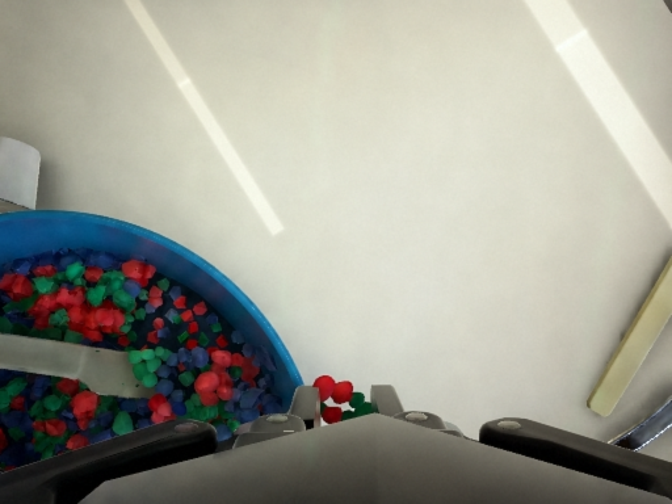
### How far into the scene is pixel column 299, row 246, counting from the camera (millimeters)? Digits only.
248

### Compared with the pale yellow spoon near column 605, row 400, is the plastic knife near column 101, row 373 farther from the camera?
Nope

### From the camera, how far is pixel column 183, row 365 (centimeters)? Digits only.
21.1

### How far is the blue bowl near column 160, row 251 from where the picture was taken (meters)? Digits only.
0.191

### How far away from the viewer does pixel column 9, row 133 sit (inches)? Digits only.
9.8

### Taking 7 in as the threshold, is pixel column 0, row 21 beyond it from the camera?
Yep

